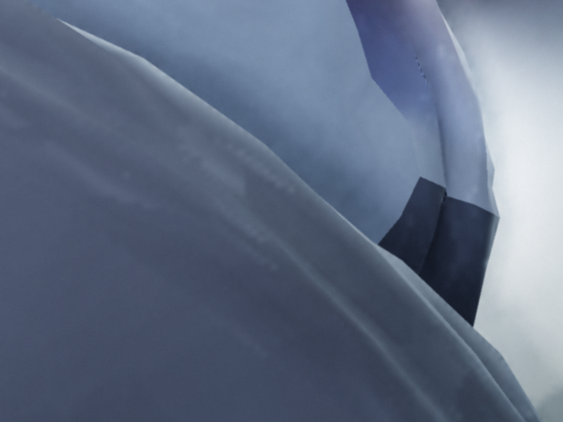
The spot at pixel (488, 133) lies at roughly 0.643 m from the camera.
The spot at pixel (444, 294) lies at roughly 0.561 m from the camera.
The spot at pixel (446, 260) lies at roughly 0.561 m from the camera.
The spot at pixel (361, 306) lies at roughly 0.410 m from the camera.
The spot at pixel (321, 389) lies at roughly 0.370 m from the camera.
The spot at pixel (381, 307) lies at roughly 0.414 m from the camera.
Measured from the camera, the spot at pixel (201, 266) is 0.376 m away.
